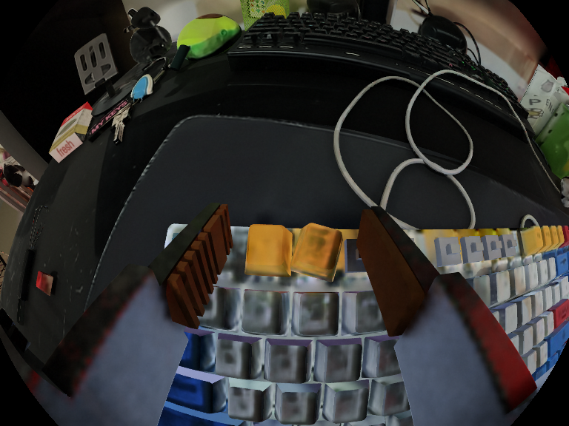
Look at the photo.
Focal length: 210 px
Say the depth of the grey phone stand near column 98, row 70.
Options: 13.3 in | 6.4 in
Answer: 6.4 in
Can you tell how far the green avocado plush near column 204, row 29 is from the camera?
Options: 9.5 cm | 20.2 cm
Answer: 20.2 cm
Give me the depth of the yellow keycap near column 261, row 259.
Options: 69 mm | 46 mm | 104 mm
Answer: 69 mm
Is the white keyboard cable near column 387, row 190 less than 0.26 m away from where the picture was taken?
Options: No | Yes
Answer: Yes
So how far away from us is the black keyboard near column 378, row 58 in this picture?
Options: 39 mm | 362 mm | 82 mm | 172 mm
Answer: 172 mm
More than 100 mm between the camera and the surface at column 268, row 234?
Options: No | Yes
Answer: No
